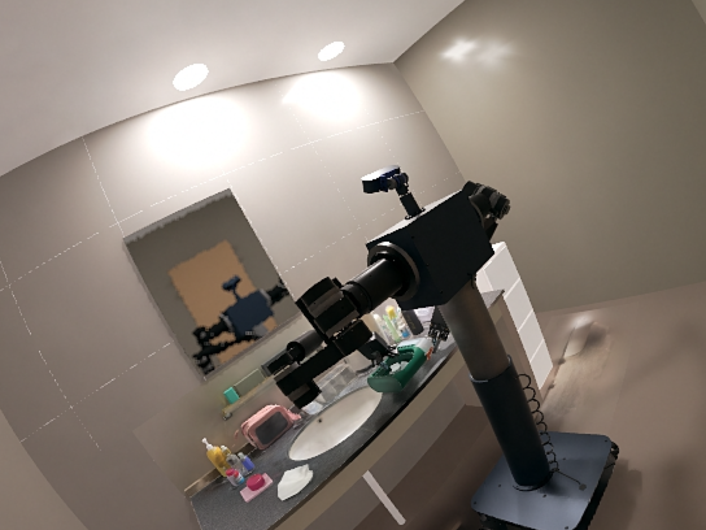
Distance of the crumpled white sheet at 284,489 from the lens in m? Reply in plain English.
1.05 meters.
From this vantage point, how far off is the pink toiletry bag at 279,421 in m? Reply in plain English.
1.49 meters, roughly.
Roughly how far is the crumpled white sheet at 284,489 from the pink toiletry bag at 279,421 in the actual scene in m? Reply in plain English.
~0.45 meters
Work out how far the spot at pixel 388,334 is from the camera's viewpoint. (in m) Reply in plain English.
The spot at pixel 388,334 sits about 1.87 meters away.
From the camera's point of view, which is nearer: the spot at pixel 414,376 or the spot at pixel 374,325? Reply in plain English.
The closer one is the spot at pixel 414,376.
